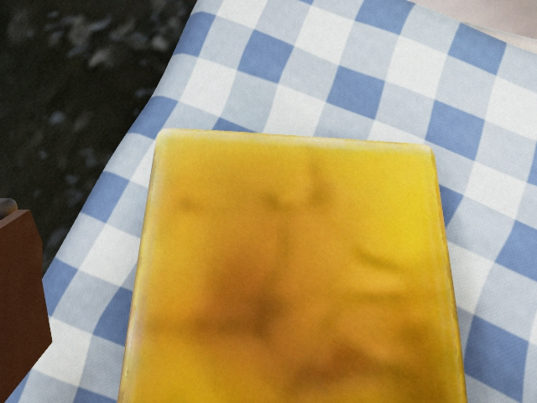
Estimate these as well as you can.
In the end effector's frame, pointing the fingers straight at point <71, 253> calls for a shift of 7.6 centimeters left and 3.4 centimeters down.
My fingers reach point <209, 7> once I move 3.3 centimeters left, 4.9 centimeters up and 13.7 centimeters forward.
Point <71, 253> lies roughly 12.1 centimeters from the fingertips.
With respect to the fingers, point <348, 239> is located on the right.
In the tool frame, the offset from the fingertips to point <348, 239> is 1.6 centimeters right, 1.6 centimeters down and 5.5 centimeters forward.
